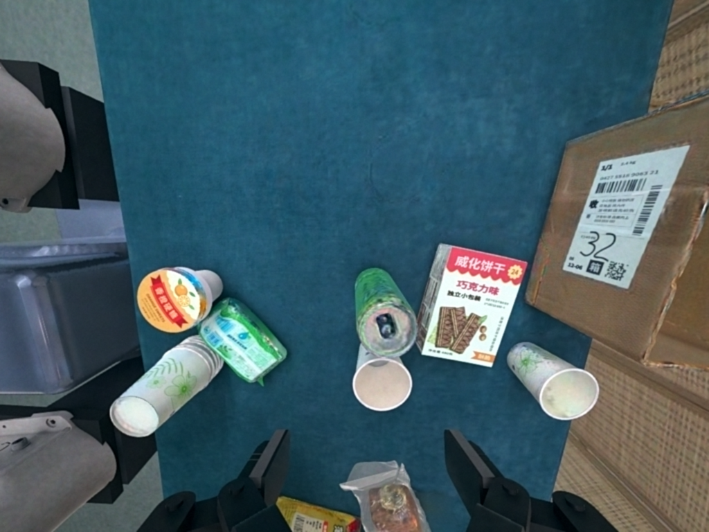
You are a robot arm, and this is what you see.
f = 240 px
how far apart the spot at (16, 95) and the green drink can seen at (377, 297)
Give it in inches. No need to be exact. Spell it out.
Answer:
nineteen inches
Quick sanity check: the green wet wipes pack seen at (223, 321) more than 5 inches out from the camera? (Y/N)
Answer:
Y
How far away from the viewer does the spot at (32, 87) sit in inches? No need to be exact. Spell it out.
Answer:
eleven inches
How far off is the bagged bread seen at (394, 499) from whoever took this picture in inches? No need to be exact. Spell it out.
Answer:
fifteen inches
From the camera, how far is the green drink can seen at (377, 297) in inches? No need to be exact. Spell it out.
Answer:
nine inches
Tell me how far into the scene the spot at (266, 493) sits, measured from the camera. Give it in inches. No need to be exact. Spell it out.
Answer:
four inches
